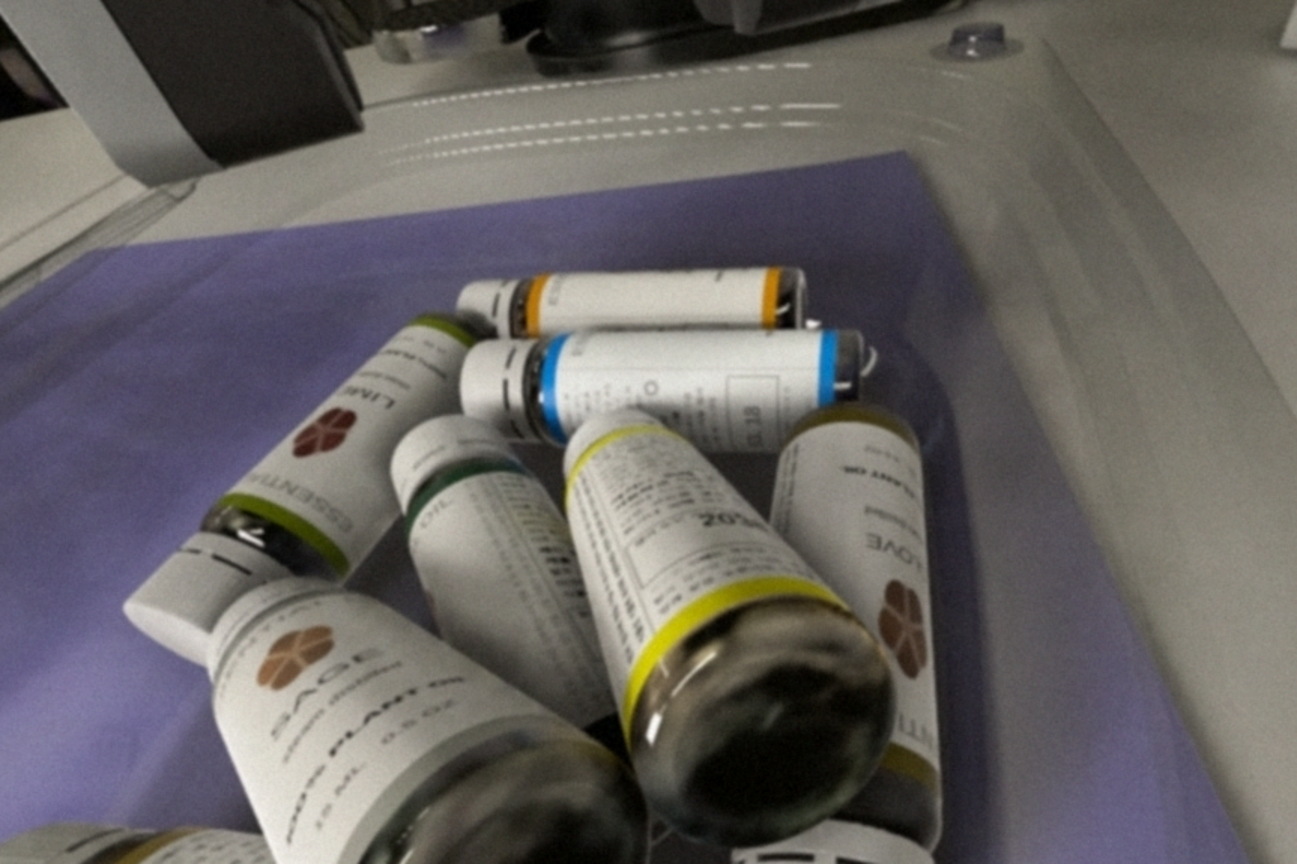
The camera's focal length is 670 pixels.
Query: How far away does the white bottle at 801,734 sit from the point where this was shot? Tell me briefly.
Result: Close to 2.3 inches.
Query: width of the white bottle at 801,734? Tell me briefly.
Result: I'd put it at 0.9 inches.
